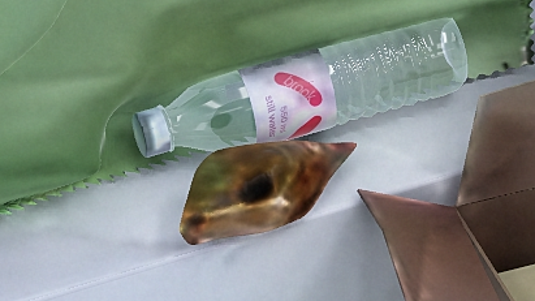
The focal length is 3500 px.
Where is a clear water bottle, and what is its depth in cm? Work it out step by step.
Pixel: (344, 78)
Edge pixels: (167, 131), (464, 49)
Size in pixels = sqrt((464 - 167)^2 + (131 - 49)^2) = 308 px
True size: about 20.8 cm
Distance from the camera = focal length * true size / size in pixels = 3500 * 20.8 / 308 = 236.4 cm
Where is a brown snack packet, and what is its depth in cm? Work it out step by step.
Pixel: (224, 203)
Edge pixels: (259, 143), (275, 229)
Size in pixels = sqrt((275 - 259)^2 + (229 - 143)^2) = 87 px
True size: about 5.9 cm
Distance from the camera = focal length * true size / size in pixels = 3500 * 5.9 / 87 = 237.4 cm
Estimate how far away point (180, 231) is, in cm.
226.6
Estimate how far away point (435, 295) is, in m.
2.23
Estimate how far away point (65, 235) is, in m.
2.30
